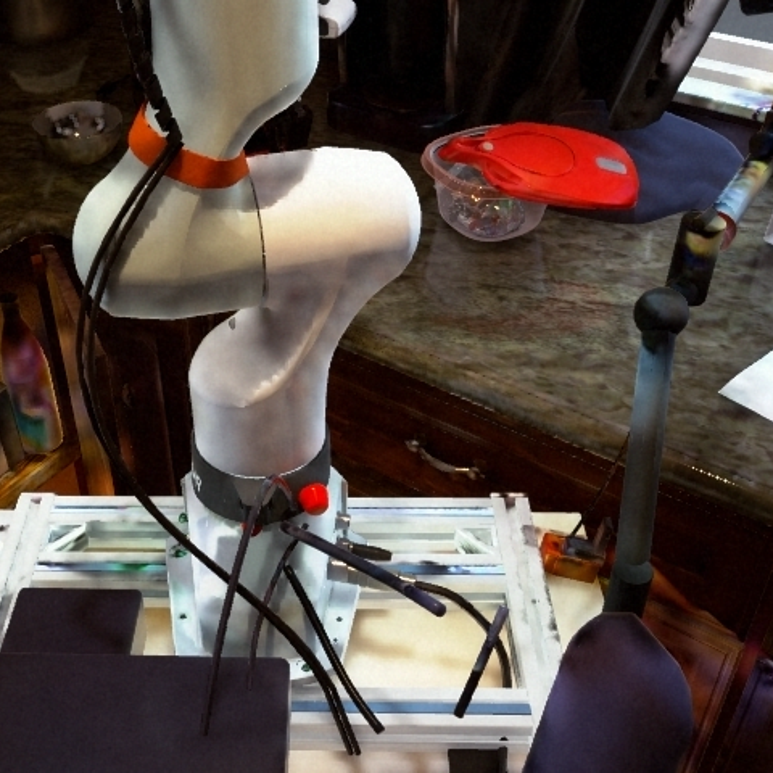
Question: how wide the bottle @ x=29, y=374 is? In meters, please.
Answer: approximately 0.07m

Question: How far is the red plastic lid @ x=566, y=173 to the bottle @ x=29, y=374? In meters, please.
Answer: approximately 0.85m

